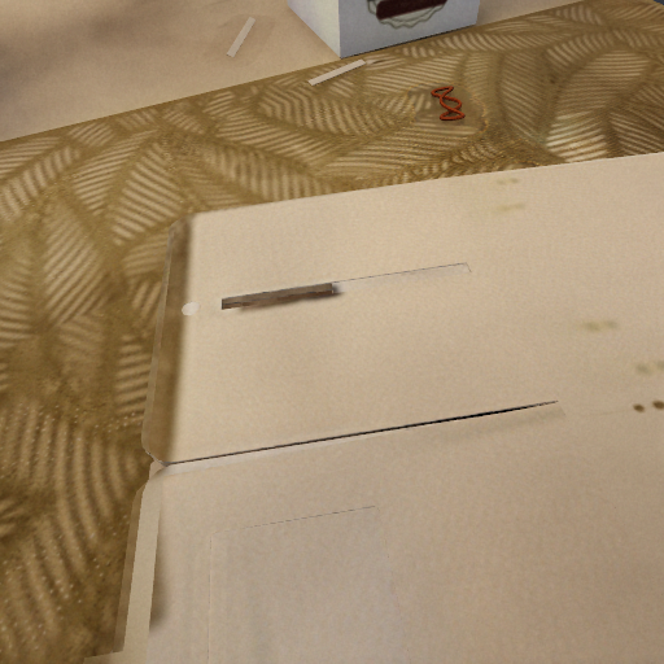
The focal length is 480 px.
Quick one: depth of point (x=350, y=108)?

In this image, the depth of point (x=350, y=108) is roughly 0.269 m.

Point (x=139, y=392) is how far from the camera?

Point (x=139, y=392) is at a depth of 0.163 m.

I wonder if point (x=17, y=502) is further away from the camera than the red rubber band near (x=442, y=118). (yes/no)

No.

